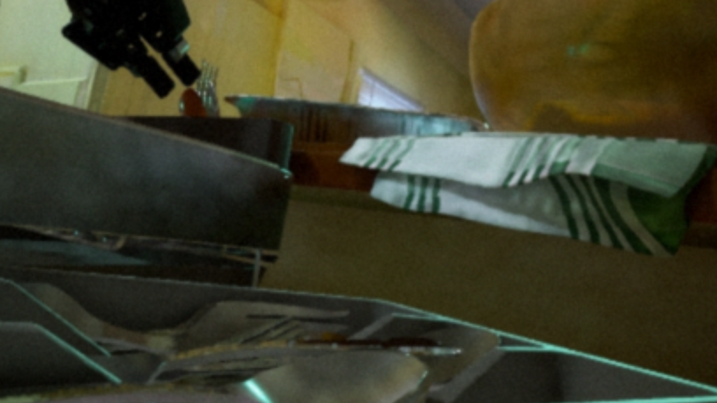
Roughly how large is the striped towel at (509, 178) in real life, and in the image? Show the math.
Actual span ≈ 23.0 cm
Edges: (341, 157), (685, 200)
Span in pixels = √((685 − 341)² + (200 − 157)²) = 347 px
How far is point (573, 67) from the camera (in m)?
0.41
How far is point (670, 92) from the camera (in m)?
0.38
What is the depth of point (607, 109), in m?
0.40
